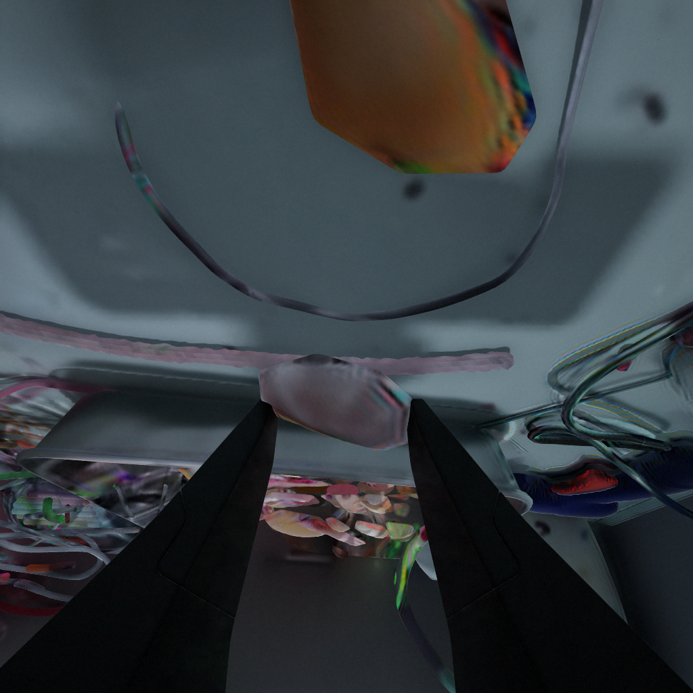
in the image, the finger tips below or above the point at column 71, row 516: above
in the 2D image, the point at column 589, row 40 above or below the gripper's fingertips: above
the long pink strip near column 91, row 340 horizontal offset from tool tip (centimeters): left: 11
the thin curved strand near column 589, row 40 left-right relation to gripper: right
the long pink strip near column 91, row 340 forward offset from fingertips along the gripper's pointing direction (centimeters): 5
